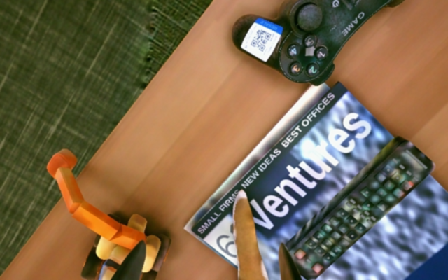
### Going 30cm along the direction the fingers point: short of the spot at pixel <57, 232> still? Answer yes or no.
no

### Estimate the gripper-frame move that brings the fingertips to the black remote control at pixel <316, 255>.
9.6cm to the right / 11.5cm down / 17.6cm forward

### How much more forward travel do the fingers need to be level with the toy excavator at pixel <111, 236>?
~14.1cm

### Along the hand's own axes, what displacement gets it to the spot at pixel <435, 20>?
19.5cm to the right / 10.8cm up / 20.2cm forward

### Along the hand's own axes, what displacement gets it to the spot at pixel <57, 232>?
17.5cm to the left / 10.9cm down / 21.2cm forward

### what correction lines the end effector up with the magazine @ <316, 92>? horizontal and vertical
9.1cm to the right / 4.4cm up

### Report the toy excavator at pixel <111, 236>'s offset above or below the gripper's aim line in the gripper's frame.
7.3cm down

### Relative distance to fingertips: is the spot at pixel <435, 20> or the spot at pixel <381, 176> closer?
the spot at pixel <381, 176>

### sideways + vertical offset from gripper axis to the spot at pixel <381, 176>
14.9cm to the right / 3.1cm down

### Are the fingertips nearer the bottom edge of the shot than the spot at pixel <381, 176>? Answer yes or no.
yes

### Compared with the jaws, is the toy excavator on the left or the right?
left

